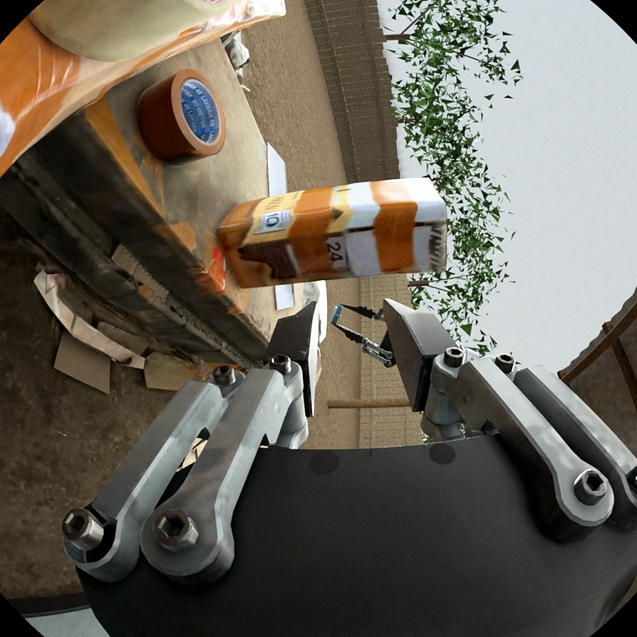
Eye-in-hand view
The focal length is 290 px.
Q1. I'm checking: the long white strip at (276,177) further than 110 cm from the camera? Answer yes or no.
A1. No

Q2. Which is nearest the camera out of the brown tape roll at (185,132) and the offcut at (180,371)? Use a full sentence.
A2. Of the brown tape roll at (185,132) and the offcut at (180,371), the camera is closer to the brown tape roll.

Q3. Determine whether the tall cardboard box at (347,223) or the cardboard offcuts at (125,357) is closer to the camera. Use a full sentence.
A3. Between the tall cardboard box at (347,223) and the cardboard offcuts at (125,357), the one more in the foreground is the tall cardboard box.

Q4. Which is farther from the spot the photo was taken from, the spot at (116,187) or the spot at (35,251)? Use a full sentence.
A4. Between the spot at (116,187) and the spot at (35,251), the more distant from the lens is the spot at (35,251).

Q5. Distance of the spot at (66,312) from the lens? [centimeters] Use a full sentence.
A5. The camera sees the spot at (66,312) at a depth of 30.7 cm.

Q6. Say the depth of the spot at (103,247). [centimeters] Use a full sentence.
A6. The spot at (103,247) appears at a camera distance of 25.7 cm.

